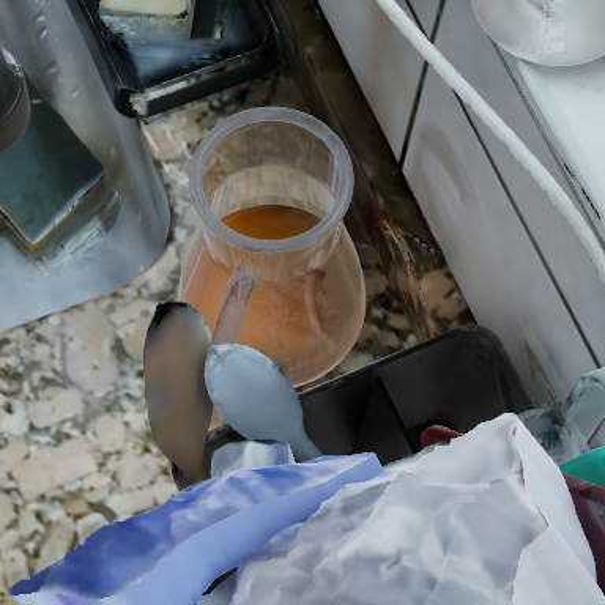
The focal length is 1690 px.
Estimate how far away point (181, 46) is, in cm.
105.0
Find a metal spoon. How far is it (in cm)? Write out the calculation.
Pixel: (256, 410)
Edges: (234, 428), (289, 382)
Size in the image = sqrt((289 - 234)^2 + (428 - 382)^2) = 72 px
Real size: about 3.4 cm
Distance from the camera = focal length * real size / size in the image = 1690 * 3.4 / 72 = 79.8 cm
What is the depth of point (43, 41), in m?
1.200
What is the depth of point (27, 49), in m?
1.202
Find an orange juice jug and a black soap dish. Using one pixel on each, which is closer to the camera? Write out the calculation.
Orange juice jug: pixel (246, 188), depth: about 92.1 cm
Black soap dish: pixel (133, 85), depth: about 103.9 cm
Depths: 92.1 < 103.9
Answer: orange juice jug
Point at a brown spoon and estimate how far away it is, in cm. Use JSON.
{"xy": [167, 330], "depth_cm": 75.9}
